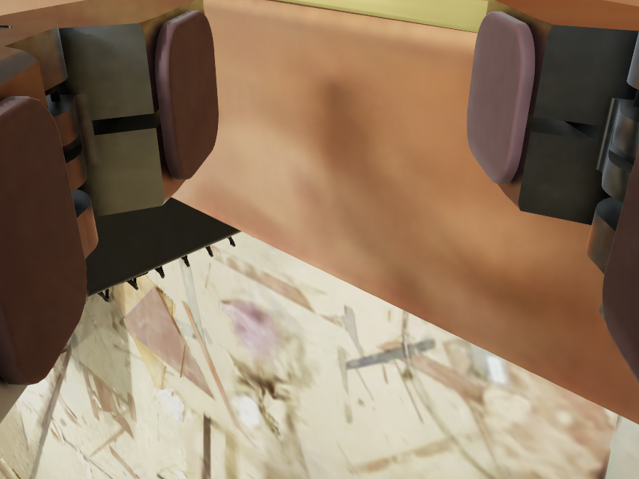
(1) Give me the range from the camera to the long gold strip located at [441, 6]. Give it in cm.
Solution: Roughly 19.3 cm from the viewpoint.
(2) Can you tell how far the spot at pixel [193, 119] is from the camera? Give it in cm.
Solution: The depth is 12.3 cm.
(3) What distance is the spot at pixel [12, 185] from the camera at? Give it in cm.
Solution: Depth: 6.2 cm.
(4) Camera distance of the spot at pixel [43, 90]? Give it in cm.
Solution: The camera is 7.4 cm from the spot at pixel [43, 90].
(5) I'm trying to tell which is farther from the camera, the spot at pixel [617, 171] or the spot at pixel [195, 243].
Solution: Farther: the spot at pixel [195, 243]
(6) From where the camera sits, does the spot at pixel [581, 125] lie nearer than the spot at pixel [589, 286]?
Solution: yes
